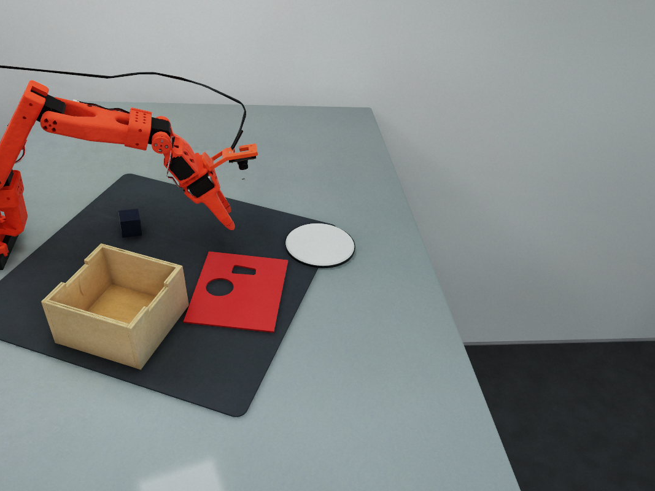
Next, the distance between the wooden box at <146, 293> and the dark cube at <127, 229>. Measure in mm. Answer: 141
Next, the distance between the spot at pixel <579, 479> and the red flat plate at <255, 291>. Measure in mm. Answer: 1110
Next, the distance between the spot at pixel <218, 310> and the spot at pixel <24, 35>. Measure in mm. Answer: 763
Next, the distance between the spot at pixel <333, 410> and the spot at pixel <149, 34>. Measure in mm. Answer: 875
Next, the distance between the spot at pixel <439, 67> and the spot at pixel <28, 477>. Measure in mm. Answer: 1094
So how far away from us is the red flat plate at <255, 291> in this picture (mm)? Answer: 903
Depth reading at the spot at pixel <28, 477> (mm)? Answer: 662
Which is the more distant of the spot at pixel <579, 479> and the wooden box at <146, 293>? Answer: spot at pixel <579, 479>
